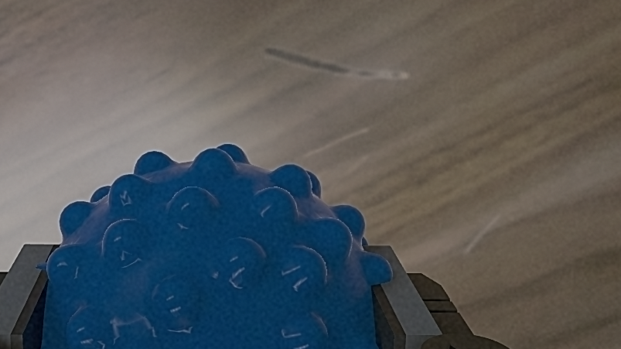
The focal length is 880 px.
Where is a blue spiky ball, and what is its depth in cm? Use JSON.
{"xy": [168, 316], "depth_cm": 11.7}
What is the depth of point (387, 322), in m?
0.122
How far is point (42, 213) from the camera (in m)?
0.238
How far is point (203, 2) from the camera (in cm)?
22.8
